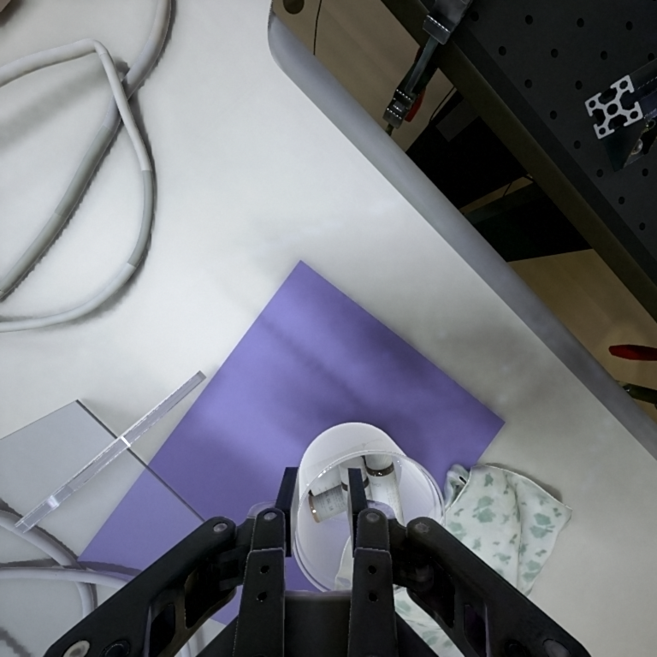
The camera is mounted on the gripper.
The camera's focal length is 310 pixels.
Question: What's the depth to the light grey cable at (58, 216), in millimetres?
Answer: 233 mm

Question: Let me know the depth of the point at (609, 506). I need it in millimetres.
Answer: 343 mm

Question: What depth would a depth sensor at the camera report for the point at (174, 244), in millimetres?
Answer: 254 mm

Question: So how far away from us is the point at (393, 181) in this picture, in millimetres?
Answer: 275 mm

Question: Not the pixel distance, the real one: how far is the light grey cable at (58, 216) from the point at (609, 506), in millimetres?
Answer: 599 mm

Question: For this image, determine the depth of the point at (612, 32). I need it in millimetres.
Answer: 232 mm

Question: the depth at the point at (175, 303), in millimetres?
Answer: 259 mm

